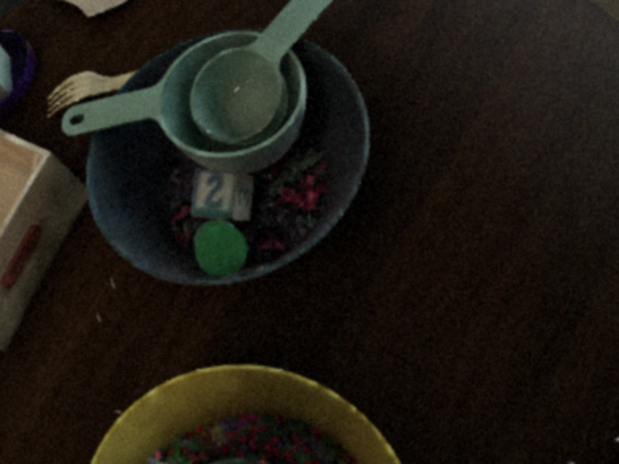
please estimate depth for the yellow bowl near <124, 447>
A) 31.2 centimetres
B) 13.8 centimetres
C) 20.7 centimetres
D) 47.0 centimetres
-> A) 31.2 centimetres
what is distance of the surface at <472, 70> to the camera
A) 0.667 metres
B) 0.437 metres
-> B) 0.437 metres
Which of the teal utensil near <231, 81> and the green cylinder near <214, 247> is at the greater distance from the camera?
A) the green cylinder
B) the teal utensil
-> B) the teal utensil
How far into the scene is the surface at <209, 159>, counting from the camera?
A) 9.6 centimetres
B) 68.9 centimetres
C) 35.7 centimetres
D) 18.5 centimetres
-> C) 35.7 centimetres
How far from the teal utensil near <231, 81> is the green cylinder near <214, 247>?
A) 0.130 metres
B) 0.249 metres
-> A) 0.130 metres
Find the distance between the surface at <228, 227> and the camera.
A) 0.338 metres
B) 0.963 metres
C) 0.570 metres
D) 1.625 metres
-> A) 0.338 metres
